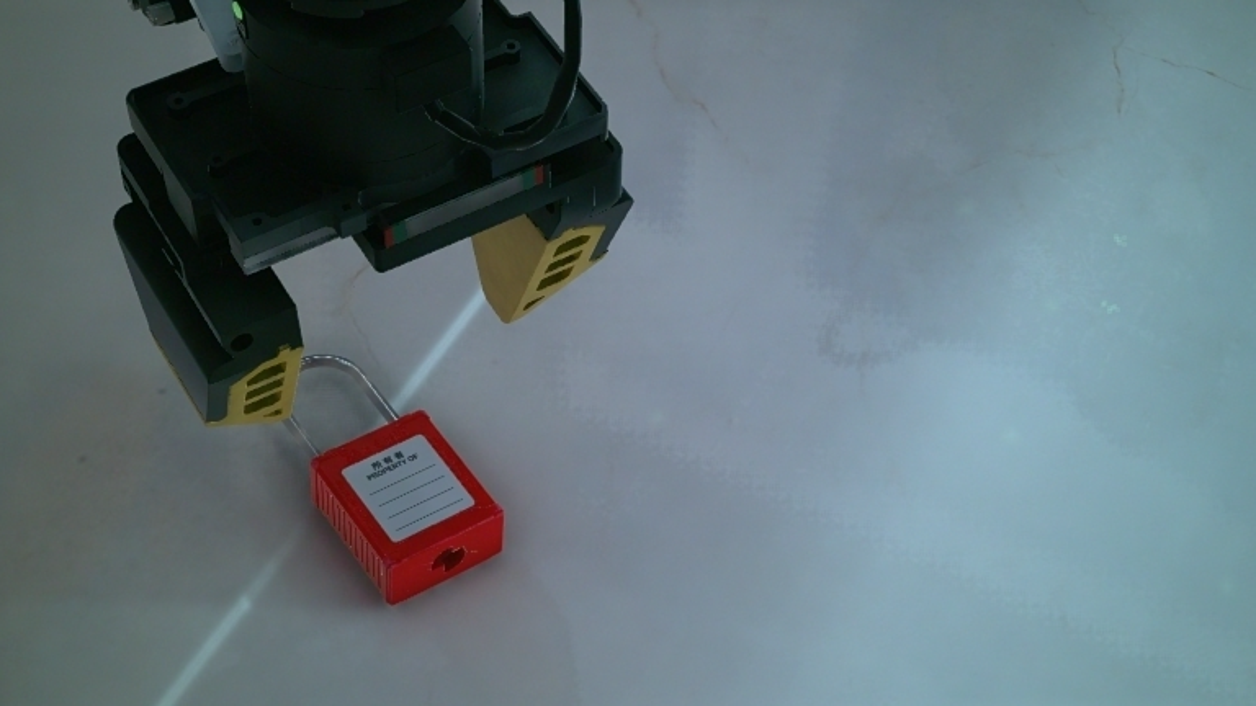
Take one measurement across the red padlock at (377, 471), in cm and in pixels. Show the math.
Actual span ≈ 4.2 cm
Endpoints: (322, 512), (438, 428)
Apparent span = sqrt((438 - 322)^2 + (512 - 428)^2) = 143 px
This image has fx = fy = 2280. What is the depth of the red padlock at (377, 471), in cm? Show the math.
Depth = focal length * actual span / apparent span = 2280 * 4.2 / 143 = 67.0 cm
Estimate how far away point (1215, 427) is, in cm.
72.0
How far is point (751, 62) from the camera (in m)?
0.822
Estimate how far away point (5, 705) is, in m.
0.622
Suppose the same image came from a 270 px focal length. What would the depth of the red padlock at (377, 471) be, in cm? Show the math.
Depth = focal length * actual span / apparent span = 270 * 4.2 / 143 = 7.9 cm
